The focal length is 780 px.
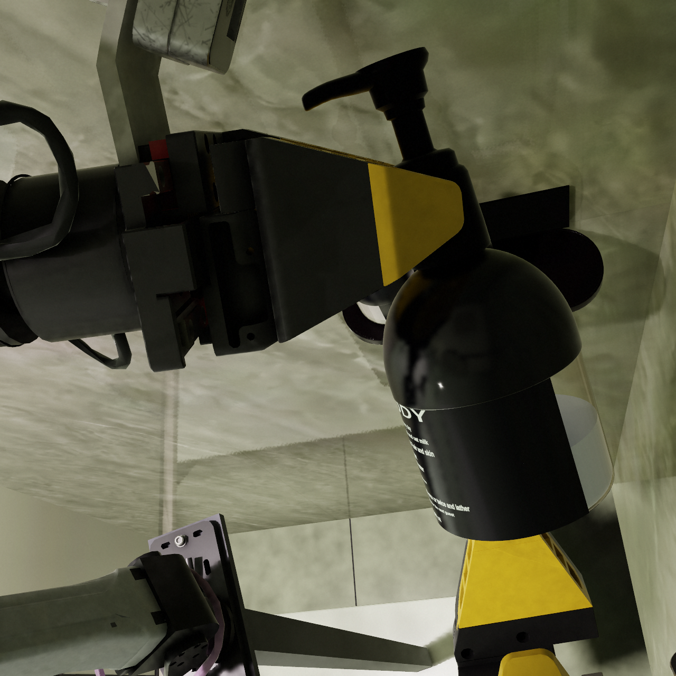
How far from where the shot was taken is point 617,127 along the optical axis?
66.7 cm

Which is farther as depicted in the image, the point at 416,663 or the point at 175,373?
the point at 416,663

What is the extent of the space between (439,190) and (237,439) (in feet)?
3.825

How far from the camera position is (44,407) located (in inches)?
45.69

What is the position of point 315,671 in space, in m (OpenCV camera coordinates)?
(-0.055, 0.805, 1.882)

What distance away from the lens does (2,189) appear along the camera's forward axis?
26.8cm

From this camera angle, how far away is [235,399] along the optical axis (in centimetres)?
118.7

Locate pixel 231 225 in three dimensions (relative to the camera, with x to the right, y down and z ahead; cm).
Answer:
(-3.1, -3.3, 22.9)

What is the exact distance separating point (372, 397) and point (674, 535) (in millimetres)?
477

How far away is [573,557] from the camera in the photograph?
6.042 feet

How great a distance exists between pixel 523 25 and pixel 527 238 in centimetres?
28.4

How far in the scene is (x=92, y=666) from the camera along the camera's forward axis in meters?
0.570

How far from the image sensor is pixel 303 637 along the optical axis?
95.5cm

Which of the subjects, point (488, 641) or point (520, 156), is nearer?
point (488, 641)

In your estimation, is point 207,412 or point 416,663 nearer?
point 207,412

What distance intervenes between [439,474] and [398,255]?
0.081 metres

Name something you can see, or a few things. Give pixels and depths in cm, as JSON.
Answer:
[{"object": "body wash bottle", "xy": [520, 356], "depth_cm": 24.1}]

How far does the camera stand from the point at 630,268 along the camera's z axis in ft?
2.946
